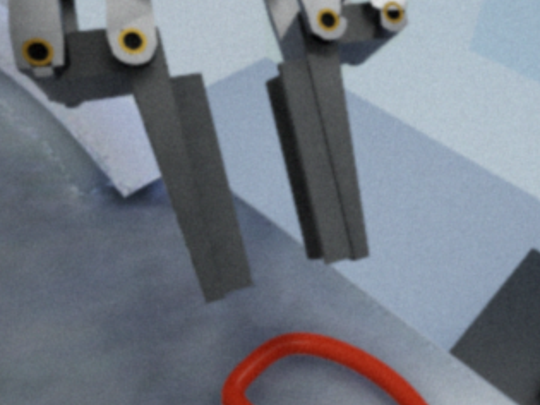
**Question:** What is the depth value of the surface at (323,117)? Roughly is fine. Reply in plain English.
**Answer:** About 0.14 meters from the camera.

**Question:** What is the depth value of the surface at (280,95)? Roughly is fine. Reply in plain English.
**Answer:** About 0.15 meters from the camera.

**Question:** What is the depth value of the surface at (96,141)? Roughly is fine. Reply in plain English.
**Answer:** About 0.27 meters from the camera.

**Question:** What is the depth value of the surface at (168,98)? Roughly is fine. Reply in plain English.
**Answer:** About 0.13 meters from the camera.

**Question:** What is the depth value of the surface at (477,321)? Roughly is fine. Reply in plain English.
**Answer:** About 1.11 meters from the camera.

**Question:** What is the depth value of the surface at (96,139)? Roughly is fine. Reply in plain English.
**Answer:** About 0.27 meters from the camera.

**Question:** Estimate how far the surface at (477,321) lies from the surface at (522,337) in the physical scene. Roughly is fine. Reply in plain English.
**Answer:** About 0.11 meters, straight-line.

